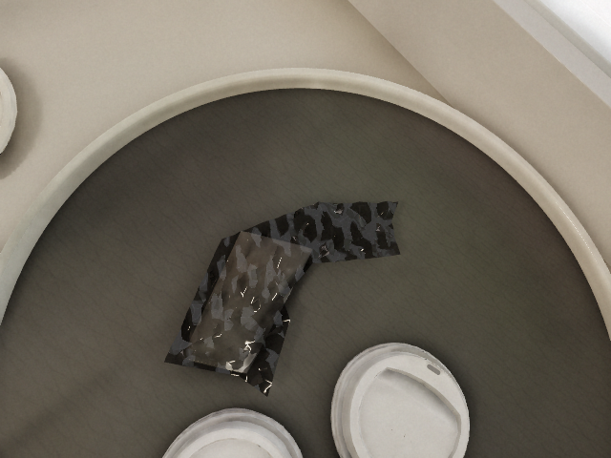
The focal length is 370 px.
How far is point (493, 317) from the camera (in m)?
0.27
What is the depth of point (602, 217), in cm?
30.4
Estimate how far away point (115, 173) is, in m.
0.27
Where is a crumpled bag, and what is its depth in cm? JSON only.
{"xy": [236, 322], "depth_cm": 23.9}
